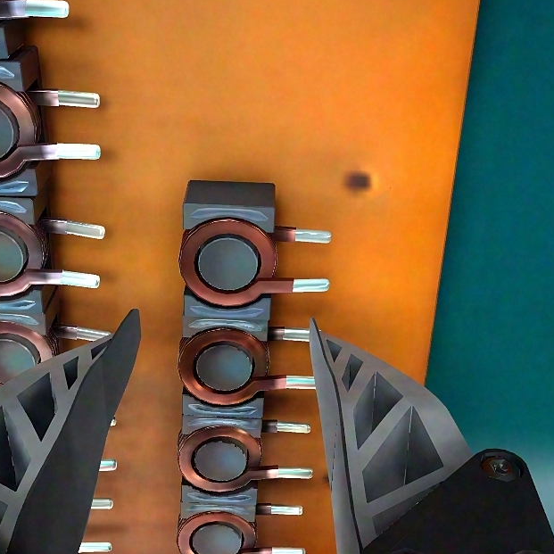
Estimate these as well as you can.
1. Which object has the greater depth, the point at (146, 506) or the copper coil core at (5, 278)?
The point at (146, 506).
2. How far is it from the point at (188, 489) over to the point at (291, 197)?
9.3 cm.
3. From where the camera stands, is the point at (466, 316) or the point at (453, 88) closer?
The point at (453, 88).
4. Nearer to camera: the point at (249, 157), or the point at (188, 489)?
The point at (249, 157).
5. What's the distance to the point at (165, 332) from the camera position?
23.6 cm.
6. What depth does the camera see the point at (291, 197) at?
21.6 cm.
